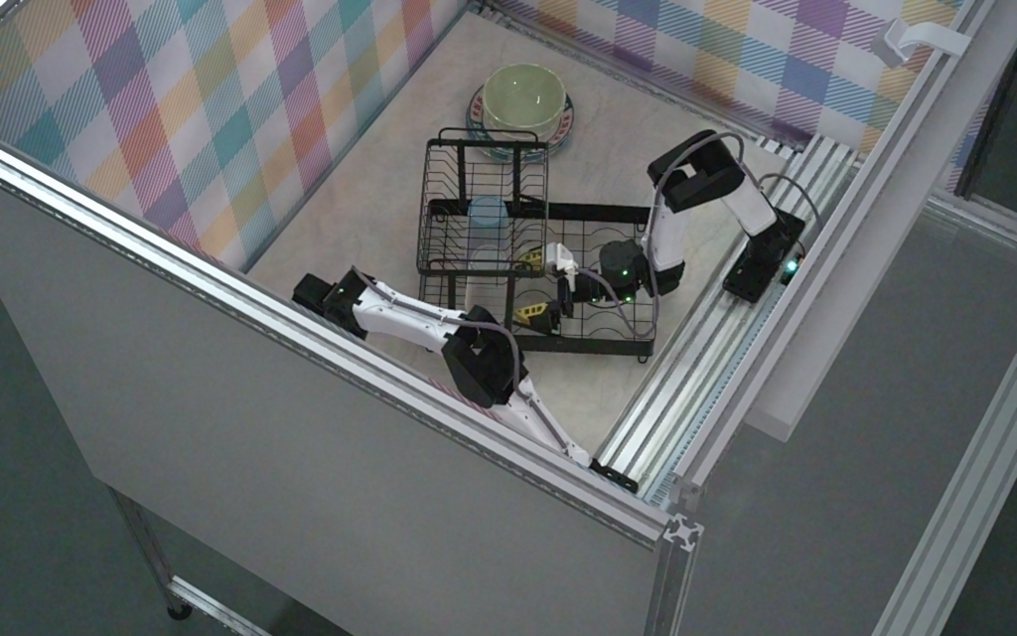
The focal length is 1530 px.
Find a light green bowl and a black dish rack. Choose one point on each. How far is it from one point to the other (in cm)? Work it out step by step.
Light green bowl: at (524, 91), depth ≈ 291.4 cm
Black dish rack: at (567, 346), depth ≈ 259.9 cm
Difference in the image plane ≈ 48.2 cm
Depth difference = 291.4 - 259.9 = 31.5 cm
Straight-line distance = sqrt(difference in the image plane^2 + depth difference^2) = sqrt(48.2^2 + 31.5^2) = 57.6 cm
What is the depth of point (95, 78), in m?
2.108
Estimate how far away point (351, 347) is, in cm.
157.3
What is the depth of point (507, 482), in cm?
163.5
